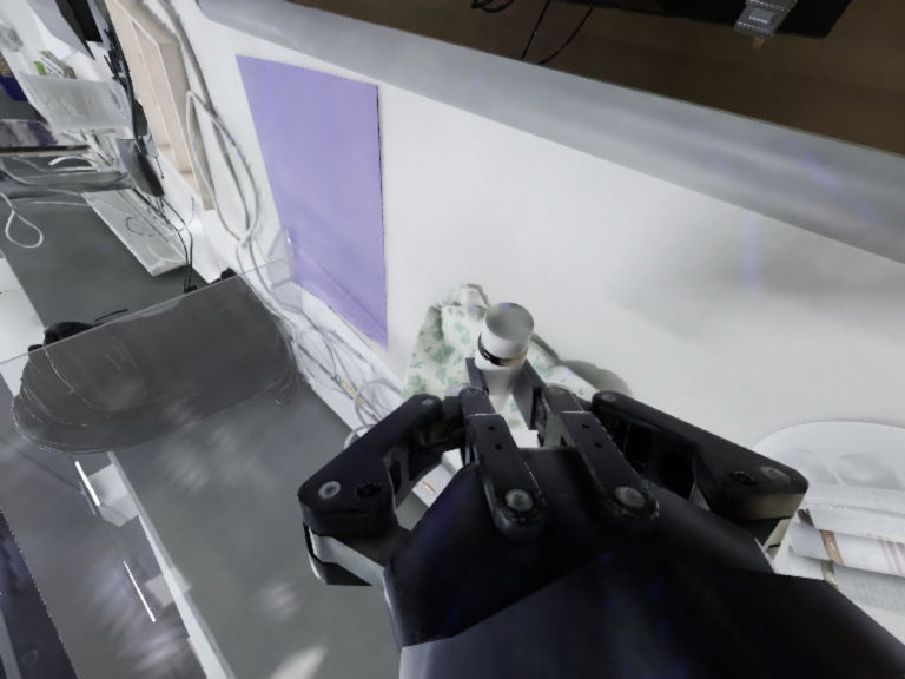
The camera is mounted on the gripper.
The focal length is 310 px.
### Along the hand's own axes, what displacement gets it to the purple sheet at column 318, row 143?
166 millimeters left, 171 millimeters up, 264 millimeters forward

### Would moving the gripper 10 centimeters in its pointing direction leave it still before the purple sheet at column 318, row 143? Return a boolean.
true

